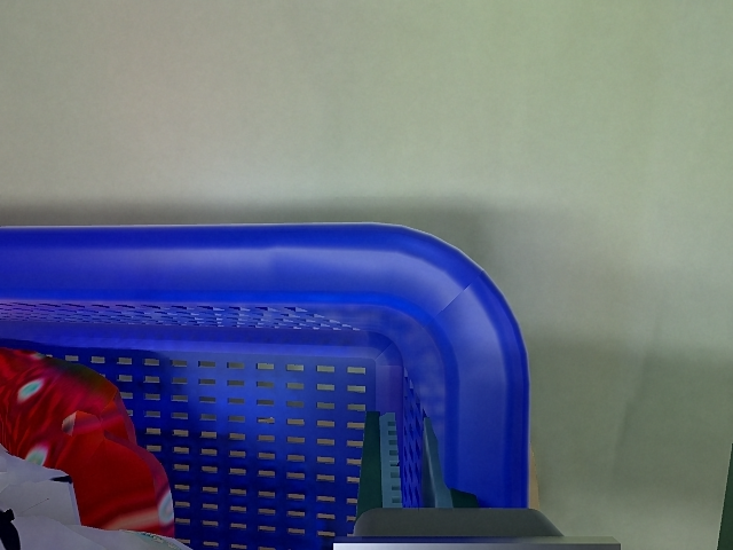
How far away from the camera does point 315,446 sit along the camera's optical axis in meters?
0.246

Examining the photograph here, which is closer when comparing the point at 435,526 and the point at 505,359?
the point at 435,526

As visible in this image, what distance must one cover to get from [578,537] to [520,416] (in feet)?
0.224

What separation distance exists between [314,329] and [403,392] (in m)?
0.040

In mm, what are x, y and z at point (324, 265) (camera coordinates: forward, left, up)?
(134, 9, 2)

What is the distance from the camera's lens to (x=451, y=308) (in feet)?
0.426

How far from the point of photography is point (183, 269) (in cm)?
14.0

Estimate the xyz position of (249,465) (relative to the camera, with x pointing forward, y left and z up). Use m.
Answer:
(0.251, 0.046, -0.075)

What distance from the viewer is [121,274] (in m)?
0.143

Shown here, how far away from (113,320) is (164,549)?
3.22 inches

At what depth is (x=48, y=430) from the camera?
209 millimetres

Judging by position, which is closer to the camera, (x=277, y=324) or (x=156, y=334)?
(x=277, y=324)

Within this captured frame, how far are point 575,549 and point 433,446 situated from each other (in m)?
0.090

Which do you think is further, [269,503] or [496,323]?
[269,503]

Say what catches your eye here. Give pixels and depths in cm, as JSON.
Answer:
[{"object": "blue plastic basket", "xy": [433, 362], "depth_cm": 15.0}]

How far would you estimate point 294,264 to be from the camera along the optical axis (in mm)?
135

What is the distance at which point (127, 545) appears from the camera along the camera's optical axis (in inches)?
7.34

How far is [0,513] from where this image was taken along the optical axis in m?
0.172
